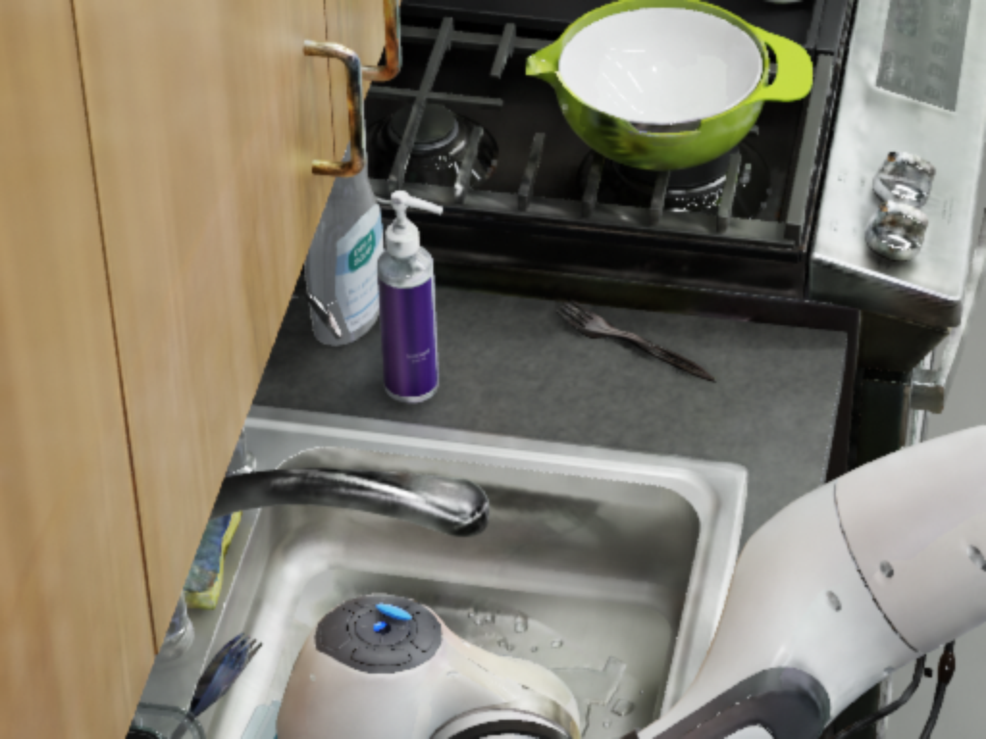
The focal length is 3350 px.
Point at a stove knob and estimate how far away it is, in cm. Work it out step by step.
Pixel: (884, 233)
Edges: (870, 218), (922, 244)
Span in pixels = √((922 - 870)² + (244 - 218)²) = 58 px
Physical span ≈ 5.0 cm
Distance from the camera = focal length · physical span / span in pixels = 3350 · 5.0 / 58 = 288.8 cm
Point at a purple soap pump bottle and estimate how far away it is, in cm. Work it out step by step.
Pixel: (413, 343)
Edges: (381, 327), (436, 323)
Span in pixels = √((436 - 381)² + (327 - 323)²) = 55 px
Physical span ≈ 4.6 cm
Distance from the camera = focal length · physical span / span in pixels = 3350 · 4.6 / 55 = 280.2 cm
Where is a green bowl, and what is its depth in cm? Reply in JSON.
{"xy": [617, 141], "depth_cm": 285.0}
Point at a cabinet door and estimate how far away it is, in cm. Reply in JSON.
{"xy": [189, 220], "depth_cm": 190.6}
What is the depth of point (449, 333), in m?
2.925
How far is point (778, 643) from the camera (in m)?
1.832
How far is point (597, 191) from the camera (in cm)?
299.6
